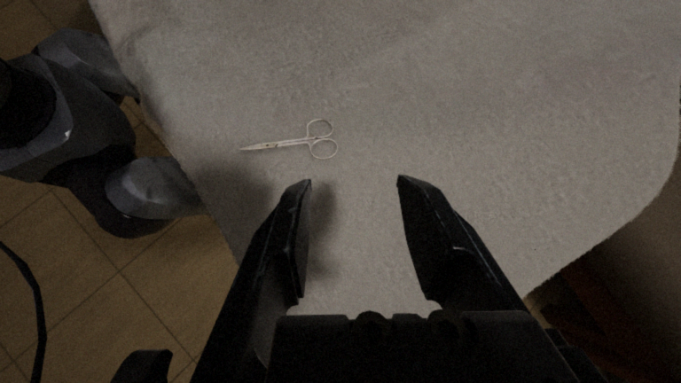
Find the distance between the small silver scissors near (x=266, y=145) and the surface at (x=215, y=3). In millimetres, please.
205 millimetres
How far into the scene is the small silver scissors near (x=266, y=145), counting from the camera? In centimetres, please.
18.6 centimetres
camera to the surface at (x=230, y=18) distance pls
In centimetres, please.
24.5 centimetres
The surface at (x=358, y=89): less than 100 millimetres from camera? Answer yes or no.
no
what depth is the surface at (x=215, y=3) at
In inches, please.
9.9 inches
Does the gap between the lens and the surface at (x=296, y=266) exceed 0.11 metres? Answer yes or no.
no
